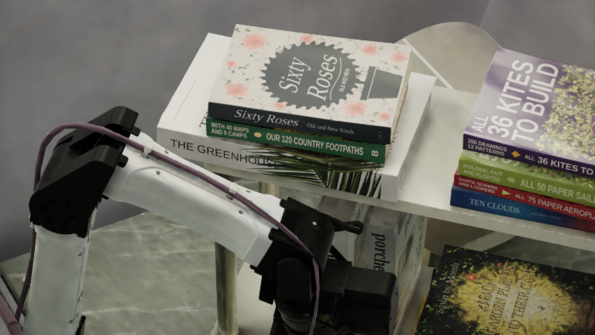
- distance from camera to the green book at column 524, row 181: 2.1m.
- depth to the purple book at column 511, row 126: 2.1m.
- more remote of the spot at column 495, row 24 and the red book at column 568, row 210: The spot at column 495, row 24.
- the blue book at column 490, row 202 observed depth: 2.1m.
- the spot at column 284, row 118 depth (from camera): 2.1m.
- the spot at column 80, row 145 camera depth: 2.1m.
